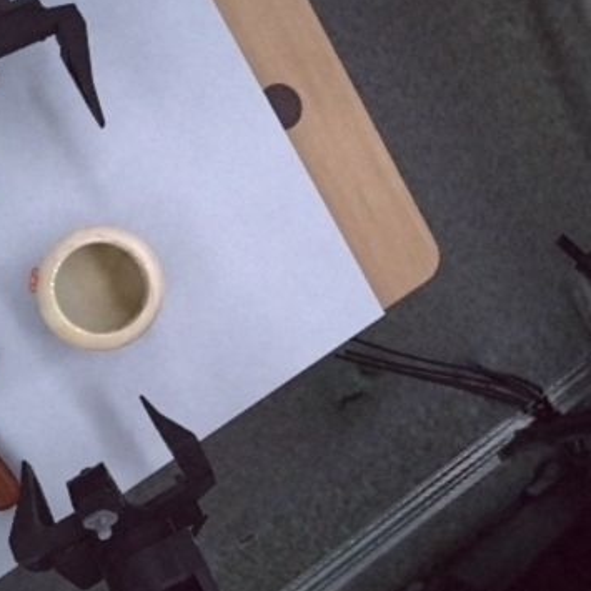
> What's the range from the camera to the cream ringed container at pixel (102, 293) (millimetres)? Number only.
589
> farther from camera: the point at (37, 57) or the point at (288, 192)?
point at (288, 192)
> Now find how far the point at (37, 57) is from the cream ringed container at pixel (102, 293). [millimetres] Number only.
227
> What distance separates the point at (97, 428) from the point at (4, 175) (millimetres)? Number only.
253
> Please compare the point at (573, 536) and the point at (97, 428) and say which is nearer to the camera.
point at (97, 428)
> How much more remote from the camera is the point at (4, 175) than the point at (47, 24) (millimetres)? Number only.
114
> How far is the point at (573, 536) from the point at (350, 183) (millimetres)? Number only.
1393
